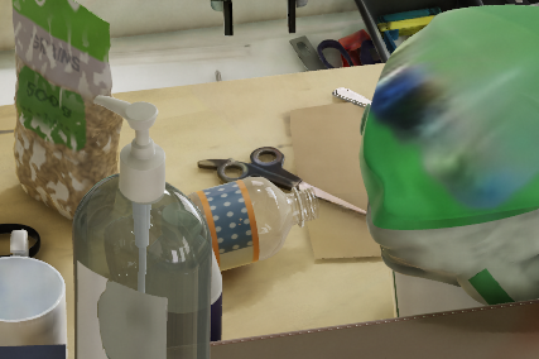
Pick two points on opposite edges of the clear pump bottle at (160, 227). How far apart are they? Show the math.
Actual size: about 9.3 cm
Edges: (72, 227), (208, 227)
Size in pixels = 208 - 72 = 136 px
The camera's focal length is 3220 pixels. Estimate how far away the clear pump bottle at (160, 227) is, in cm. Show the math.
Depth = focal length * actual size / size in pixels = 3220 * 9.3 / 136 = 220.2 cm
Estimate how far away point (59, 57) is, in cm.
262.4
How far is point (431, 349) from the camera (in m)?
2.319
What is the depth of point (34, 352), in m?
2.320
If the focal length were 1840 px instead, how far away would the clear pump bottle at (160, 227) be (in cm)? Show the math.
Depth = focal length * actual size / size in pixels = 1840 * 9.3 / 136 = 125.8 cm
